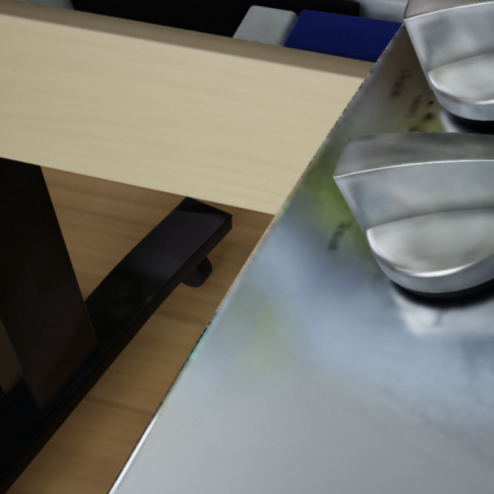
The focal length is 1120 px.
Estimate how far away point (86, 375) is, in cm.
123.8
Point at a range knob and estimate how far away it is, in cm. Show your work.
Pixel: (401, 184)
Edge pixels: (439, 131), (445, 297)
Size in the image = √((445 - 439)² + (297 - 131)²) = 166 px
True size ≈ 4.5 cm
Depth = focal length · true size / size in the image = 1120 · 4.5 / 166 = 30.4 cm
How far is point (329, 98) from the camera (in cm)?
50.4
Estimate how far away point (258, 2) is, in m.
0.61
